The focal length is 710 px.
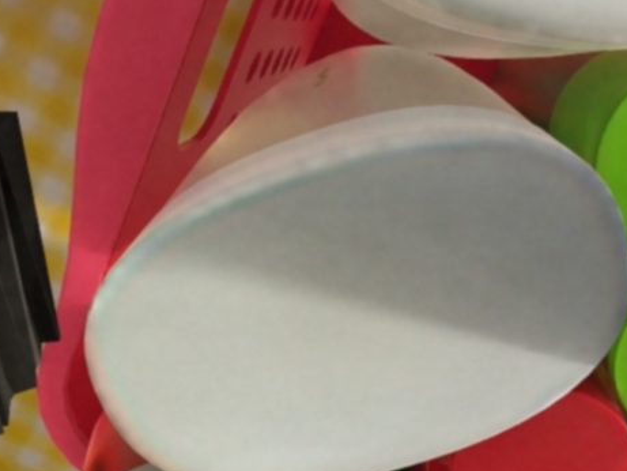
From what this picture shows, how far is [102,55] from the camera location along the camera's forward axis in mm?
113

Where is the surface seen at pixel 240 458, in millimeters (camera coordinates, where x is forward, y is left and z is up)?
(78, 8, -24)

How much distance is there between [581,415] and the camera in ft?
0.48

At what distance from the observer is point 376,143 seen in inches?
2.64

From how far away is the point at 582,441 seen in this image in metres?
0.15

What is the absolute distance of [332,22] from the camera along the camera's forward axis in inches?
9.63

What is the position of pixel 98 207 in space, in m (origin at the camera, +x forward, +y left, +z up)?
(0.121, 0.035, 0.005)

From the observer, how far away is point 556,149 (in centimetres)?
6.6

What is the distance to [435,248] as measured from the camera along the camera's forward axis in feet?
0.23

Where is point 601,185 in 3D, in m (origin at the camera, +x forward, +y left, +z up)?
(0.067, -0.028, 0.005)

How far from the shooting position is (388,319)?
72mm

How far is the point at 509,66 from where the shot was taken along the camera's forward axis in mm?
225
